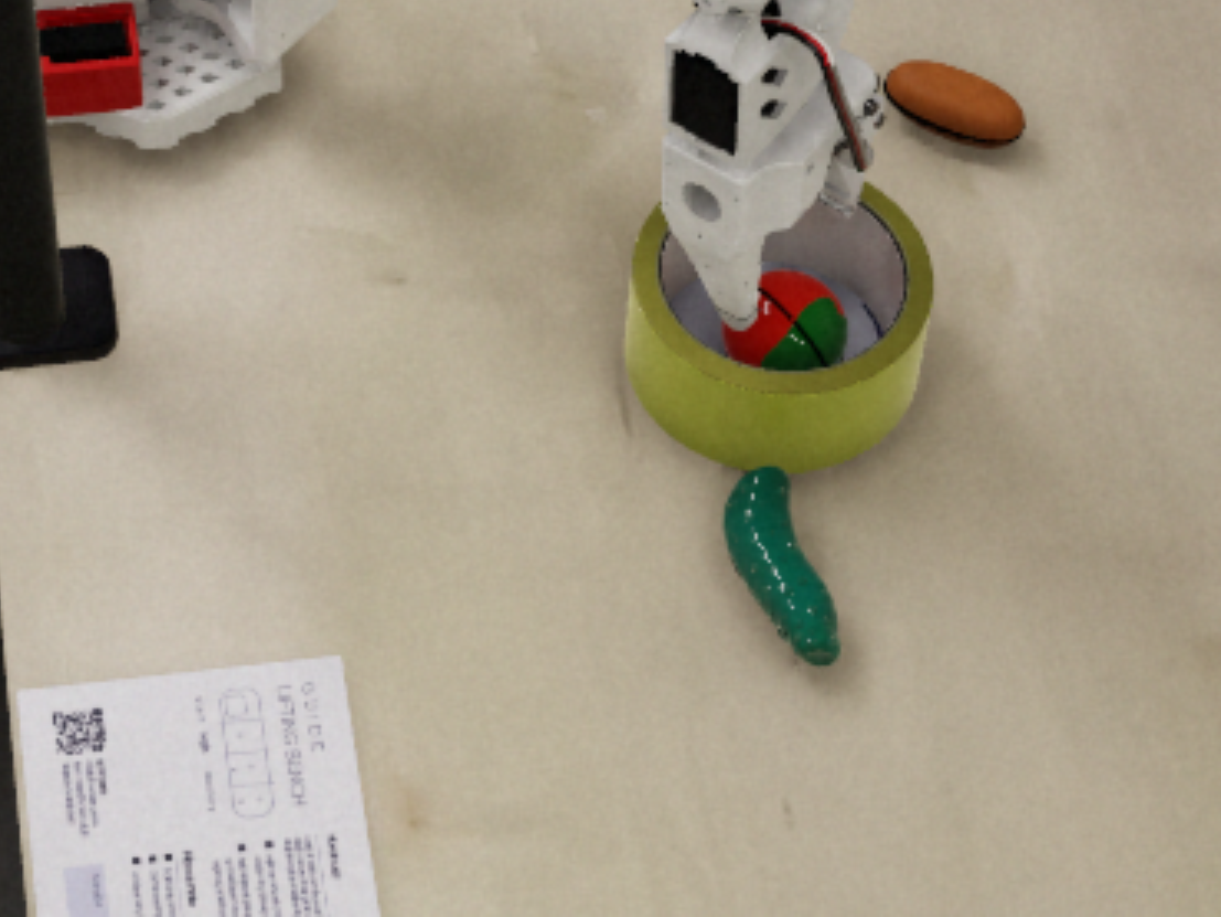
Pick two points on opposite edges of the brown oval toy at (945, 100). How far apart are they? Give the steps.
Actual size ≈ 5.0 cm
Endpoints: (887, 77), (1021, 131)
Size in pixels = √((1021 - 887)² + (131 - 77)²) = 144 px
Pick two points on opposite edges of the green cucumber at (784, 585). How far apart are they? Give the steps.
Actual size ≈ 6.6 cm
Endpoints: (744, 475), (813, 665)
Size in pixels = √((813 - 744)² + (665 - 475)²) = 202 px
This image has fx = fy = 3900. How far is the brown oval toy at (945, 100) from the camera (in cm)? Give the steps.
Distance from the camera = focal length × actual size / size in pixels = 3900 × 5.0 / 144 = 135.4 cm
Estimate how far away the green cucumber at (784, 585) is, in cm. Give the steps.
Distance from the camera = focal length × actual size / size in pixels = 3900 × 6.6 / 202 = 127.4 cm
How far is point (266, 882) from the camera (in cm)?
118.1
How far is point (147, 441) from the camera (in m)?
1.283
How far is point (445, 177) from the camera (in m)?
1.353
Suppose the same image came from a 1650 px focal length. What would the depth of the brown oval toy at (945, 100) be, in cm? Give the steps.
Distance from the camera = focal length × actual size / size in pixels = 1650 × 5.0 / 144 = 57.3 cm
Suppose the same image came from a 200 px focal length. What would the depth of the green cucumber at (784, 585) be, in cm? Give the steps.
Distance from the camera = focal length × actual size / size in pixels = 200 × 6.6 / 202 = 6.5 cm
